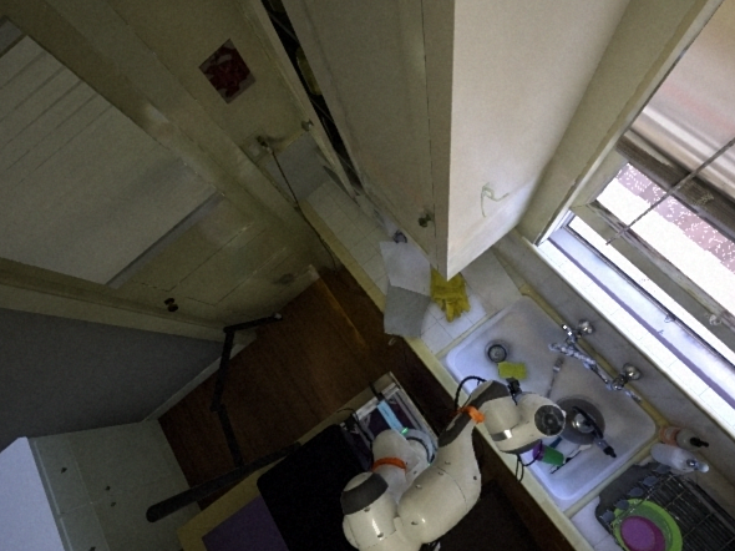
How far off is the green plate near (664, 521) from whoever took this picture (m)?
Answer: 0.98
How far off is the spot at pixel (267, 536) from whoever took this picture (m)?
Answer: 1.30
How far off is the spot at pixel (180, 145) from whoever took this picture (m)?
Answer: 1.26
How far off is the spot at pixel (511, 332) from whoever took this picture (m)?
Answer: 1.52
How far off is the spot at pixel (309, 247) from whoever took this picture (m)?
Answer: 2.14
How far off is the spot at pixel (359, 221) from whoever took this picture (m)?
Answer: 1.68
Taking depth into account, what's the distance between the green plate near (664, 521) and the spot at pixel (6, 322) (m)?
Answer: 2.46
